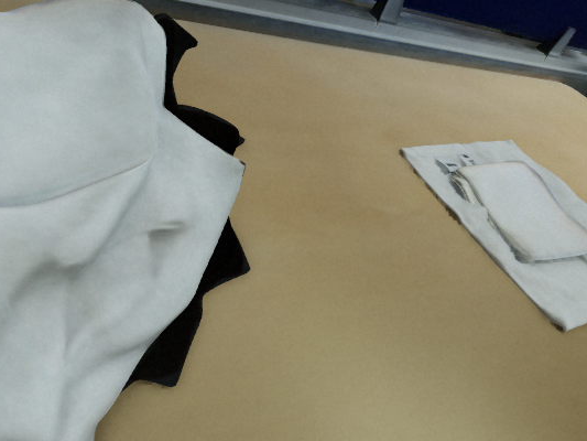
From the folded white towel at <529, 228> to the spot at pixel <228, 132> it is 404 mm.
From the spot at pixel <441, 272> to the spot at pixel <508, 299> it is 79 mm.
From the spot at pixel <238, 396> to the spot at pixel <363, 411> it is 96 mm.
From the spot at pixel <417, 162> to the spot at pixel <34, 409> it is 490 mm.
